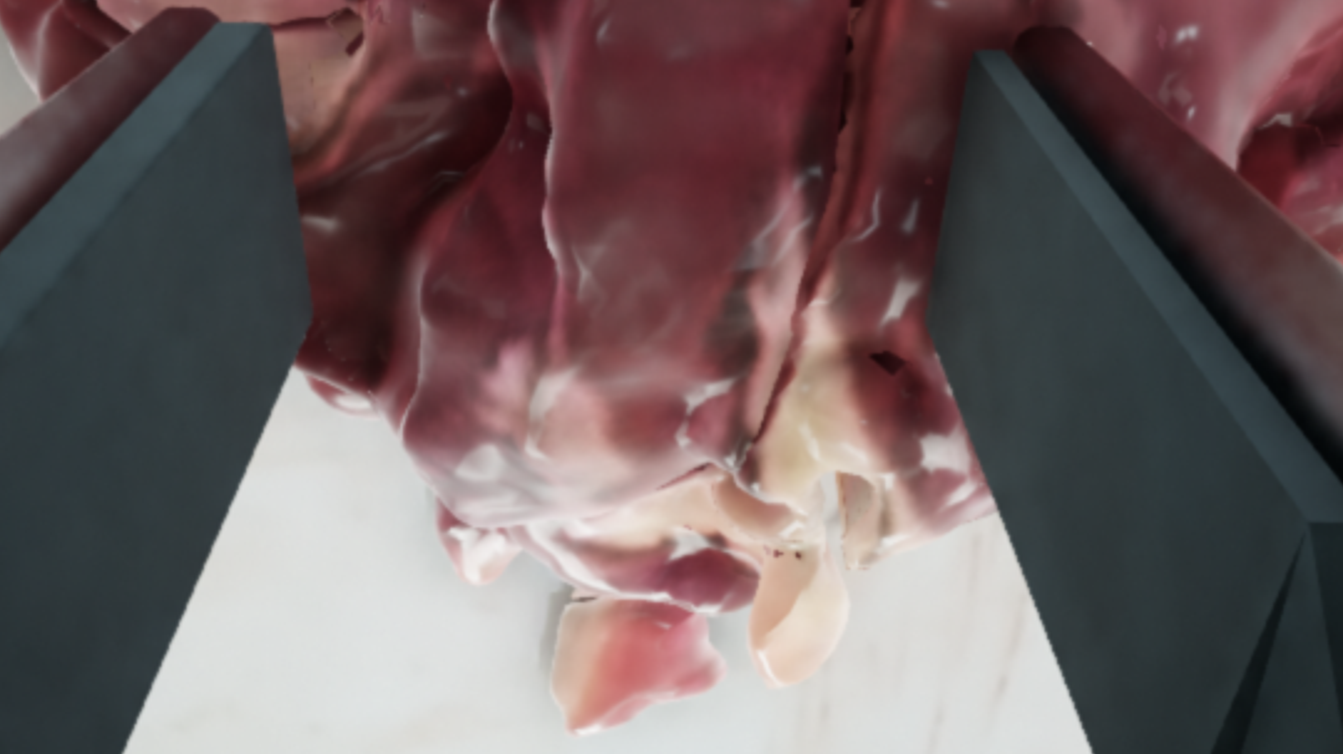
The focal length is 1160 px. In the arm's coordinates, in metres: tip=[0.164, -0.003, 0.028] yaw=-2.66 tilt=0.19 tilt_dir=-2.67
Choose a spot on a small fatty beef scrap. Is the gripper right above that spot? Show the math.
Small fatty beef scrap: pixel (642, 660)
Spot straight below the gripper: (586, 99)
Gap right in the picture ≈ 0.016 m
Gap up in the picture ≈ -0.114 m
Picture right, in the arm's axes = (cos(yaw), sin(yaw)) = (cos(-2.66), sin(-2.66)) = (-0.886, -0.463)
Picture up, in the arm's axes = (-sin(yaw), cos(yaw)) = (0.463, -0.886)
Move = gap right × picture right + gap up × picture up = 0.016 × (-0.886, -0.463) + (-0.114) × (0.463, -0.886) = (-0.067, 0.094) m
Goal = tip + move = (0.164, -0.003) + (-0.067, 0.094) = (0.097, 0.091) m
Distance to move = √((-0.067)² + 0.094²) = 0.115 m
Lined up (within 0.02 m)? 0.115 ≥ 0.02, so no
